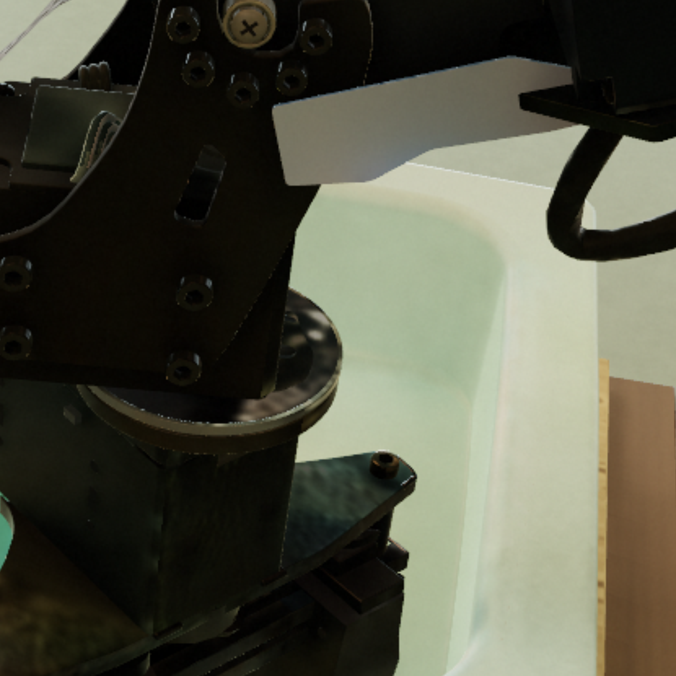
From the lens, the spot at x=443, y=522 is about 21.4 in away.
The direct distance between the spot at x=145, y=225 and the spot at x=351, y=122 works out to 1.2 in.
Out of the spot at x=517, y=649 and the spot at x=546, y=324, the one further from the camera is the spot at x=546, y=324.
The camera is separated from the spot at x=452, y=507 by 21.6 in.
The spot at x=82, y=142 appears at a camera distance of 9.9 in.
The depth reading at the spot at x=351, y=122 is 9.1 in.
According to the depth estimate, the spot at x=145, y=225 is 9.5 in from the camera.
